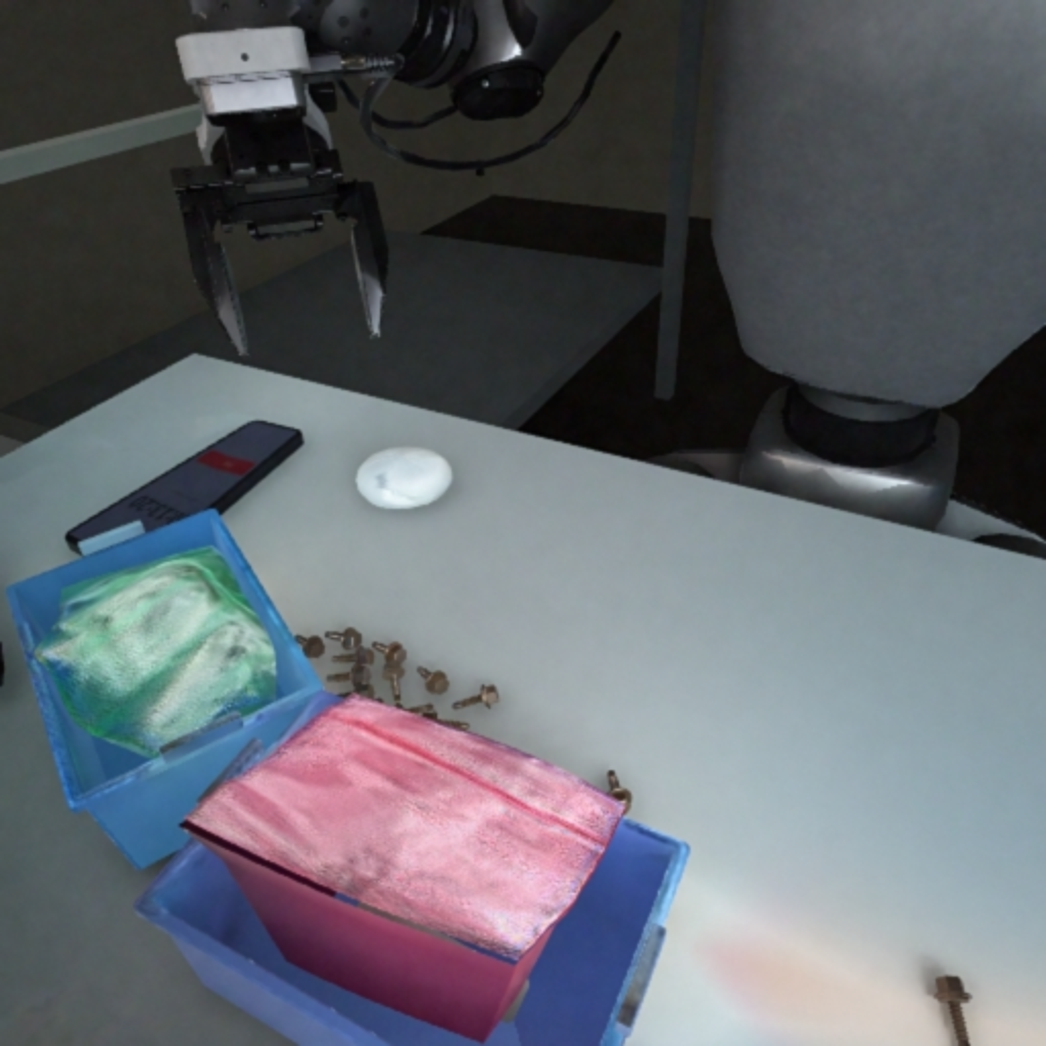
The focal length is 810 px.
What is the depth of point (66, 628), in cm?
33.7
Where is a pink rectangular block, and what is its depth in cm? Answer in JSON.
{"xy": [393, 836], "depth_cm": 23.7}
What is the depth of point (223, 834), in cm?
23.1
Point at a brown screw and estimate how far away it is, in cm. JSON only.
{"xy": [946, 991], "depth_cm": 25.2}
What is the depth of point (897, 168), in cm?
36.2
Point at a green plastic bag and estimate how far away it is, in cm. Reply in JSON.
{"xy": [201, 648], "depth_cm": 31.6}
